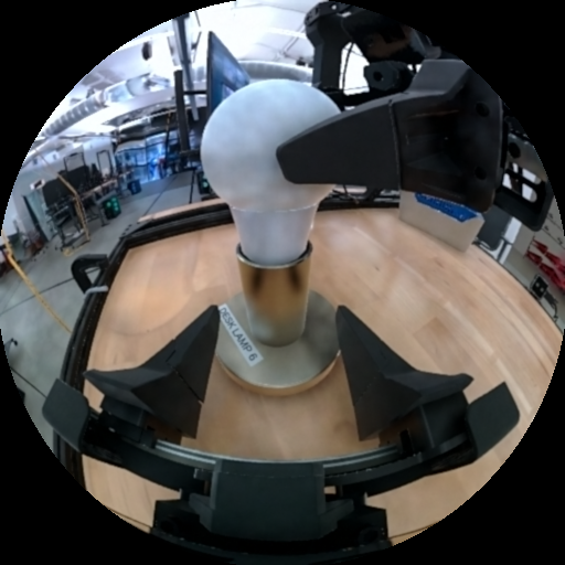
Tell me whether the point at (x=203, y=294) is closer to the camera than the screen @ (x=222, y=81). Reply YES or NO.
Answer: YES
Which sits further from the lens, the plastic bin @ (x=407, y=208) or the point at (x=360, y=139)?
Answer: The plastic bin @ (x=407, y=208), I'd say.
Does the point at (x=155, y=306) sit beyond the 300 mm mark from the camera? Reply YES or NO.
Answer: NO
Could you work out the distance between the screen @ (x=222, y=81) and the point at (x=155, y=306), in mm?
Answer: Just about 936 mm.
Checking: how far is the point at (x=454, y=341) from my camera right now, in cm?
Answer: Roughly 13.7 cm.
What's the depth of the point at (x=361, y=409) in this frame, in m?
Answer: The camera is 0.073 m from the point at (x=361, y=409).
